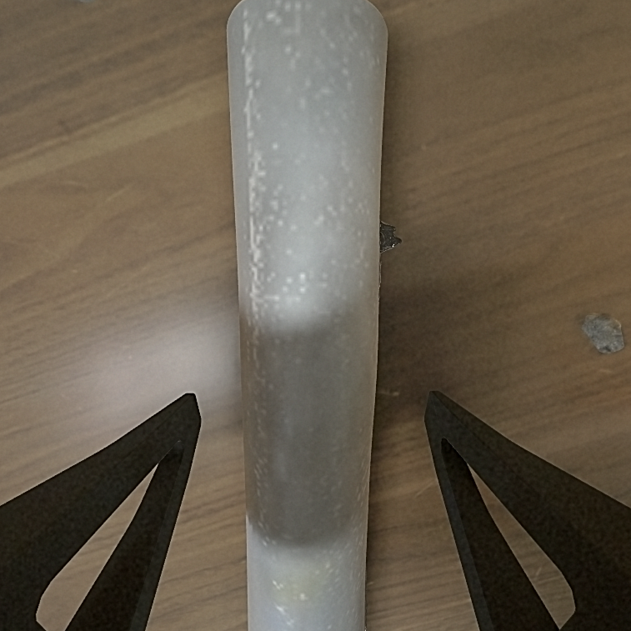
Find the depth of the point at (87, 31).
Roughly 10.7 centimetres from the viewpoint.

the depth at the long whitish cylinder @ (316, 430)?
The camera is 9.0 centimetres from the long whitish cylinder @ (316, 430).

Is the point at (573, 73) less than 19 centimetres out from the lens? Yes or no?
Yes.

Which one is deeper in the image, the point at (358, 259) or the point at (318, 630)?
That's the point at (318, 630).

